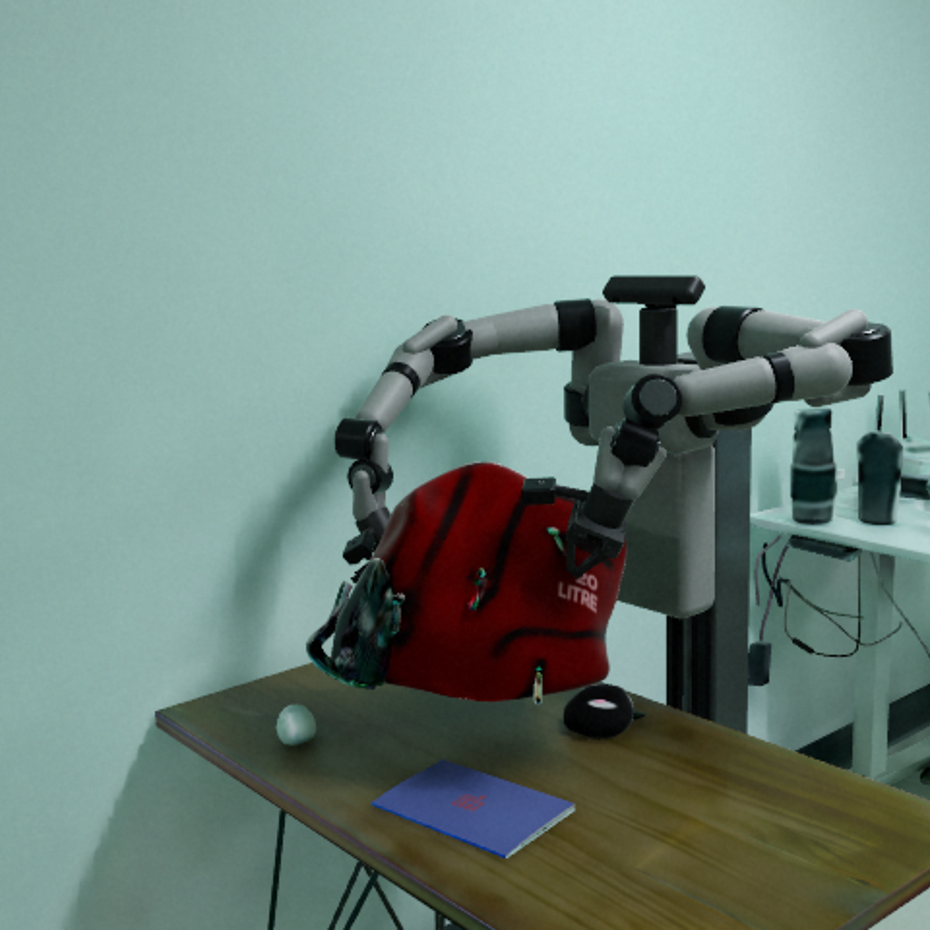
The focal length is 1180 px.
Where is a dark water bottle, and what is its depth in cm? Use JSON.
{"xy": [816, 460], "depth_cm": 256.7}
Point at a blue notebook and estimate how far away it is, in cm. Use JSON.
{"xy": [481, 820], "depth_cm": 146.4}
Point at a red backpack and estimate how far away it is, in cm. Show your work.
Pixel: (442, 558)
Edges: (366, 566), (615, 603)
Span in pixels = sqrt((615 - 366)^2 + (603 - 566)^2) = 252 px
Real span ≈ 35.6 cm
Distance from the camera = focal length * real span / span in pixels = 1180 * 35.6 / 252 = 166.7 cm
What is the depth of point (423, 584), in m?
1.584
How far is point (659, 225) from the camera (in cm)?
244.0
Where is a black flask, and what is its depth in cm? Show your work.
Pixel: (886, 460)
Edges: (879, 432), (879, 525)
Span in pixels = 525 - 432 = 93 px
Real span ≈ 20.1 cm
Distance from the camera = focal length * real span / span in pixels = 1180 * 20.1 / 93 = 255.0 cm
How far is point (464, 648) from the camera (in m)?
1.543
